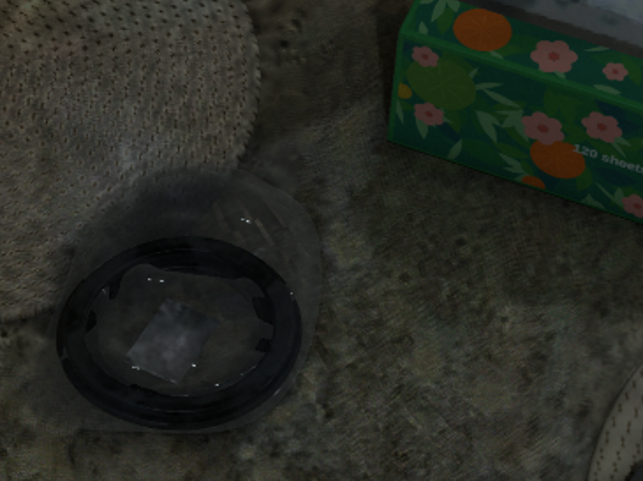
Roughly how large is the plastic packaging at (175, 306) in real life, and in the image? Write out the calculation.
Physical span ~ 13.8 cm
Opposite edges: (70, 268), (306, 355)
Span in pixels = sqrt((306 - 70)**2 + (355 - 268)**2) = 252 px
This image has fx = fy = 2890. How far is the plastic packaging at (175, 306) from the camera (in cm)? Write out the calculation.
Depth = focal length * physical span / span in pixels = 2890 * 13.8 / 252 = 158.3 cm
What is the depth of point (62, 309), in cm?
152.3
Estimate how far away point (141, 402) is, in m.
1.48
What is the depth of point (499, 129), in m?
1.58
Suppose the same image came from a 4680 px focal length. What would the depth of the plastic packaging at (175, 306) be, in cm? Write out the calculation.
Depth = focal length * physical span / span in pixels = 4680 * 13.8 / 252 = 256.3 cm
